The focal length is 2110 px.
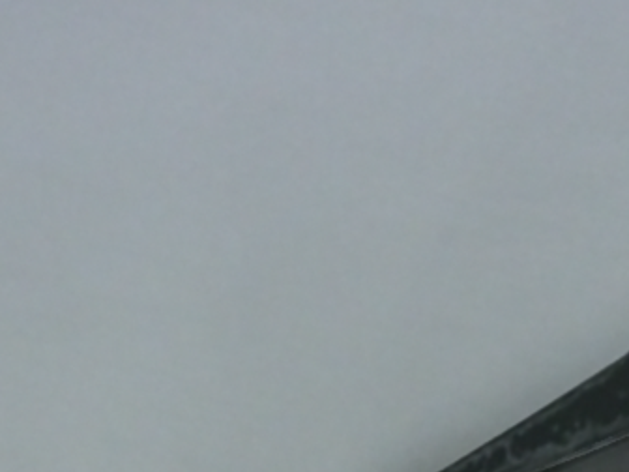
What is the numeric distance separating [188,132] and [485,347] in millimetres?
43

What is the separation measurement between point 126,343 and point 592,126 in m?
0.06

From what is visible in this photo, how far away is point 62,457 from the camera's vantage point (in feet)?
0.75

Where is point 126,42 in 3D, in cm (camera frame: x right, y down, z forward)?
(-2.2, -2.2, 24.9)

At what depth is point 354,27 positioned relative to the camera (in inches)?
9.78

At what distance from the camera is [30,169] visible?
244mm

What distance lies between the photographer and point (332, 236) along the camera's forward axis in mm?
238

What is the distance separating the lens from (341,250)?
237 mm

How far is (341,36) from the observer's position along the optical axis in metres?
0.25

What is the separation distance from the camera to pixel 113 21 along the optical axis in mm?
251

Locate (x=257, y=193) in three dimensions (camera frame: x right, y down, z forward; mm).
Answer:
(-6, -5, 241)

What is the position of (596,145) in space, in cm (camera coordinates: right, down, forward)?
(3.2, -1.0, 24.0)

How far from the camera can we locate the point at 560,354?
0.756 ft

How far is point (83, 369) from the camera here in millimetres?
233
